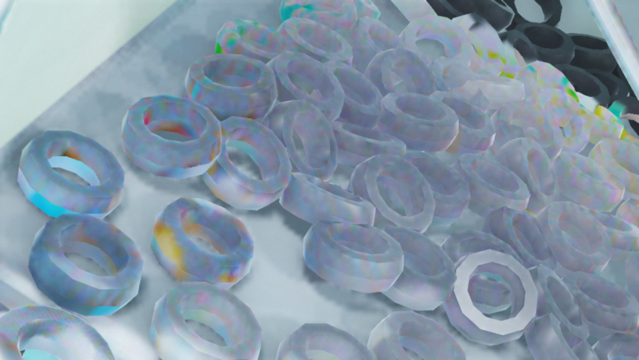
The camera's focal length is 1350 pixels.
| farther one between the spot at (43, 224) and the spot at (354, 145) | The spot at (354, 145). |
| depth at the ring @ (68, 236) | 15.8 in. |
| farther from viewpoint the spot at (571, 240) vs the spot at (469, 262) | The spot at (571, 240). |
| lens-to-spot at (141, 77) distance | 19.9 in. |
